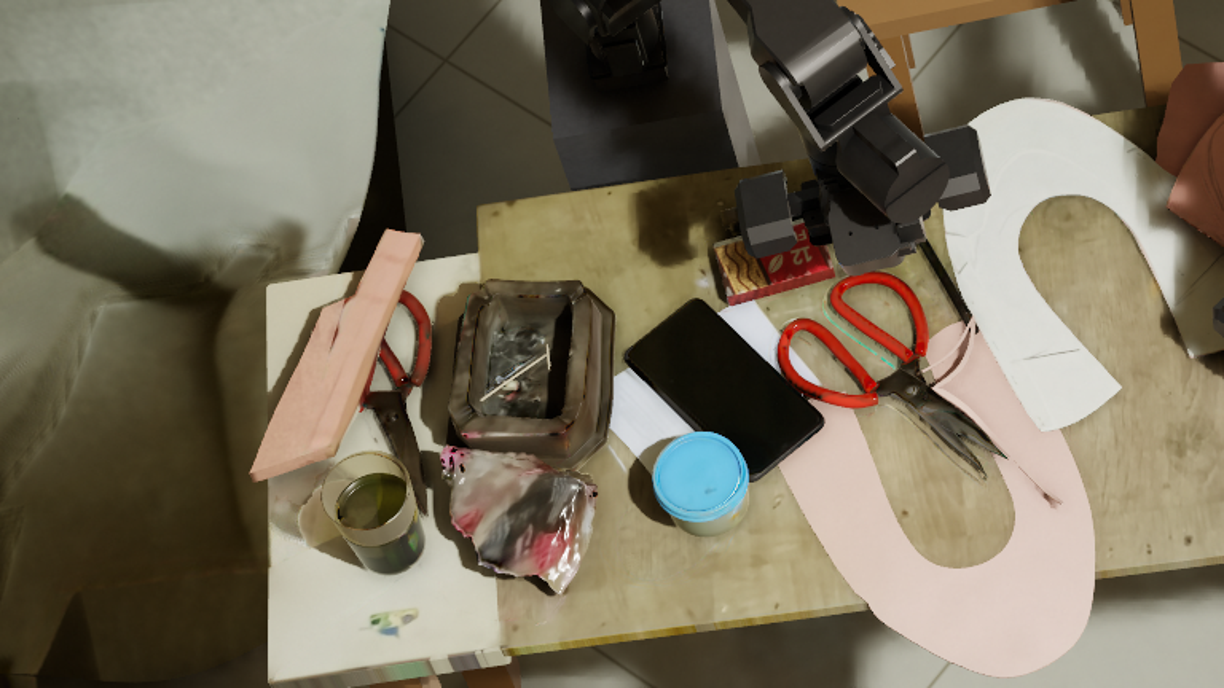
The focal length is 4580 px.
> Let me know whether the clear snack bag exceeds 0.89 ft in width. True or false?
false
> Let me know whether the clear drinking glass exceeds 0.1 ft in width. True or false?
true
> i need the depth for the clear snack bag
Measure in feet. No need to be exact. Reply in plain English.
It's about 11 ft away.
